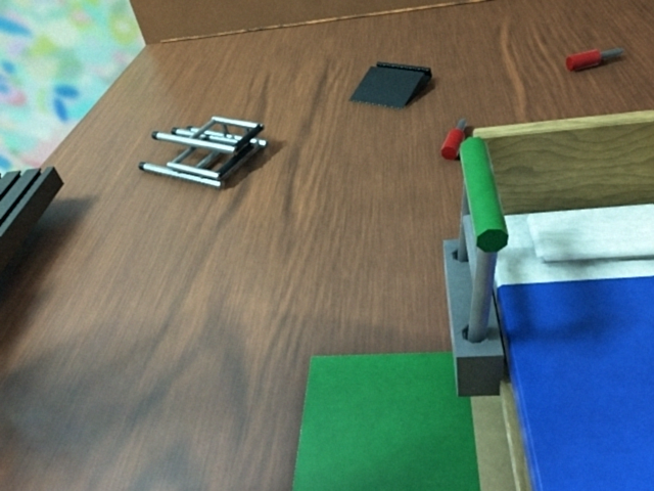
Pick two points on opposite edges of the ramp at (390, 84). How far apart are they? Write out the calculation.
Actual size ≈ 6.5 cm
Endpoints: (361, 80), (423, 89)
Apparent size = √((423 - 361)² + (89 - 80)²) = 63 px
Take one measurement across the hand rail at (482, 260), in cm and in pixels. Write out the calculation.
Actual size ≈ 8.3 cm
Endpoints: (481, 341), (485, 142)
Apparent size = √((485 - 481)² + (341 - 142)²) = 199 px
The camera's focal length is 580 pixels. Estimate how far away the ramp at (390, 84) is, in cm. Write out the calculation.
Distance = focal length × actual size / apparent size = 580 × 6.5 / 63 = 59.8 cm
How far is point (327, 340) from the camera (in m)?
0.356
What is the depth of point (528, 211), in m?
0.302
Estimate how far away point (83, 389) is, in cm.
35.9
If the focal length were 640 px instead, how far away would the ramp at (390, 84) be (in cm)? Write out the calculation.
Distance = focal length × actual size / apparent size = 640 × 6.5 / 63 = 66.0 cm
